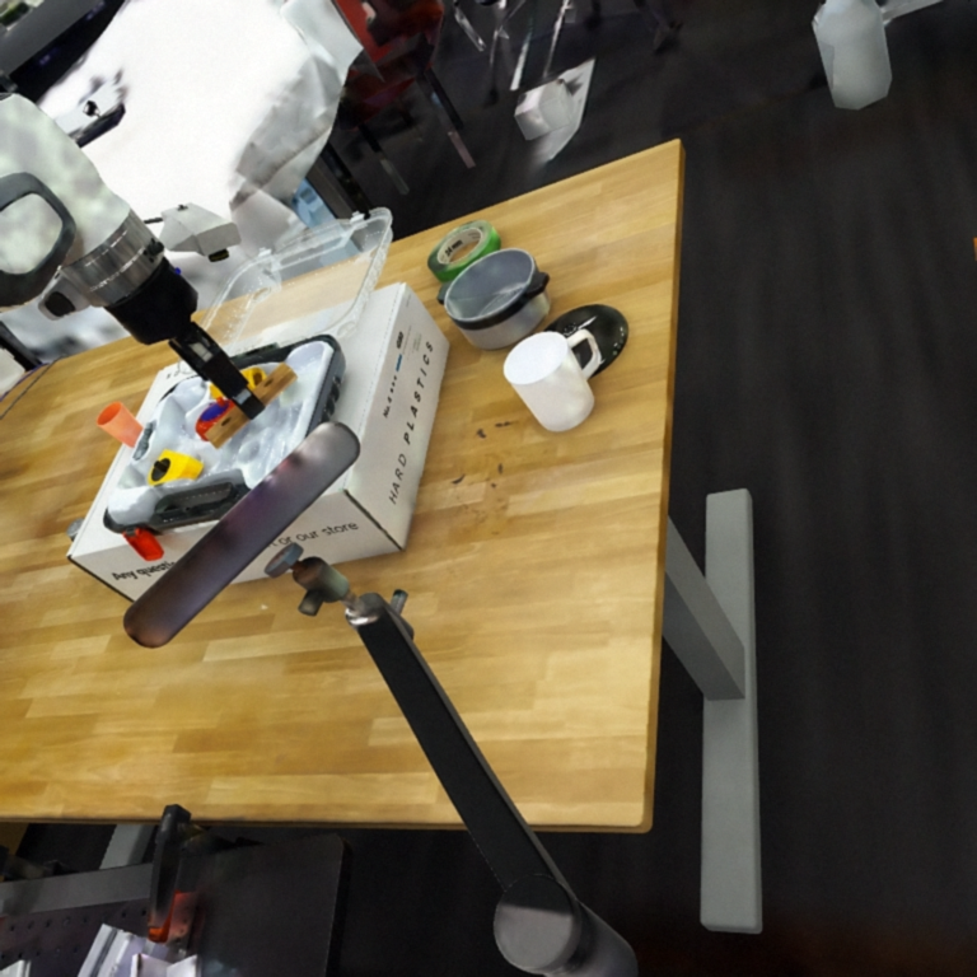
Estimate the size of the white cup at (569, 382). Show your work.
Real size ≈ 10.1 cm
Opposite edges: (533, 335), (590, 410)
Size in pixels = √((590 - 533)² + (410 - 335)²) = 94 px
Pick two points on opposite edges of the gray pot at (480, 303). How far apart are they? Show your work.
Real size ≈ 11.9 cm
Opposite edges: (459, 328), (540, 272)
Size in pixels = √((540 - 459)² + (328 - 272)²) = 98 px
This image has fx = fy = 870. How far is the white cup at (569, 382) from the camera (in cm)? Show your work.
Distance = focal length · real size / size in pixels = 870 · 10.1 / 94 = 93.5 cm
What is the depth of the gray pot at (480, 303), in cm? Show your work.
Distance = focal length · real size / size in pixels = 870 · 11.9 / 98 = 105.6 cm
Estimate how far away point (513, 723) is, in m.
0.752
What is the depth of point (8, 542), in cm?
140.1
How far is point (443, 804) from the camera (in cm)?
73.7
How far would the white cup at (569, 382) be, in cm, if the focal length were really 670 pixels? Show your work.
Distance = focal length · real size / size in pixels = 670 · 10.1 / 94 = 72.0 cm
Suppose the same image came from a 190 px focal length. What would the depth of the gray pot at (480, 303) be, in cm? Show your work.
Distance = focal length · real size / size in pixels = 190 · 11.9 / 98 = 23.1 cm
